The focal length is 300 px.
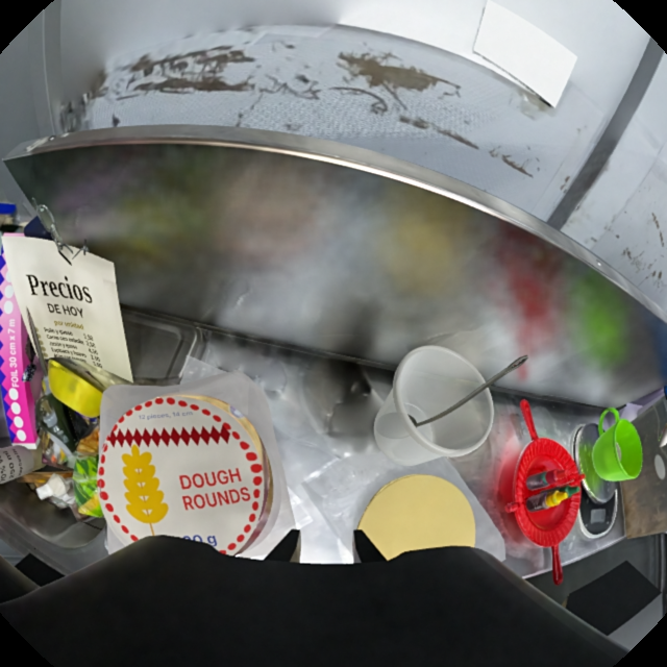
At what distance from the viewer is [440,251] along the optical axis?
0.193m

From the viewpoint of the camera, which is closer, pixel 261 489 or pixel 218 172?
pixel 218 172

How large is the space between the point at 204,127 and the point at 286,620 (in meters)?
0.205

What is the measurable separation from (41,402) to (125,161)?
15.69 inches

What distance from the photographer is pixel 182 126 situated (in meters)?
0.138

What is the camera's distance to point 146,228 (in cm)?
20.0

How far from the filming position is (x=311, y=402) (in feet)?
1.178

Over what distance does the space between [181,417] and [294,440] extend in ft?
0.442

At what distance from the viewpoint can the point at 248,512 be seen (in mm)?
211

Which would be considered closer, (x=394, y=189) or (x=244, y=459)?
(x=394, y=189)

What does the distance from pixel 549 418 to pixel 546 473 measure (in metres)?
0.153

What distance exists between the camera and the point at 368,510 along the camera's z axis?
0.283 metres

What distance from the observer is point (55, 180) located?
143 millimetres

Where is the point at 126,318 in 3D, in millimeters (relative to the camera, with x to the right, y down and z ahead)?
(-291, -21, 352)

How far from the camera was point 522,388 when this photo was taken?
408mm

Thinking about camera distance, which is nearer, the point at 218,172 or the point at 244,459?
the point at 218,172

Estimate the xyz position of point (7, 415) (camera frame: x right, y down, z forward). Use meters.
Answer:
(-0.503, 0.126, 0.251)
